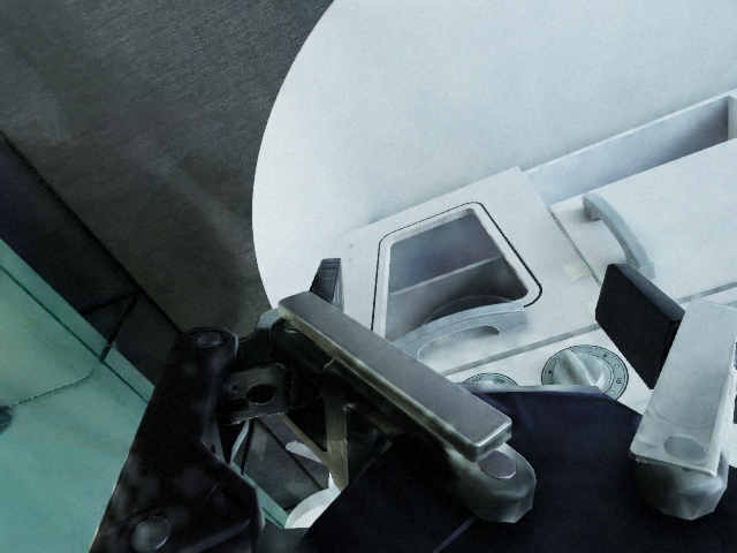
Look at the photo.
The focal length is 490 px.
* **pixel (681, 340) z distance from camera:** 9 cm
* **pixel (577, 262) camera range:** 45 cm
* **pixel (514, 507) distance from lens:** 7 cm
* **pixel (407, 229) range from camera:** 61 cm
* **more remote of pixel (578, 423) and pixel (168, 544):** Pixel (578, 423)
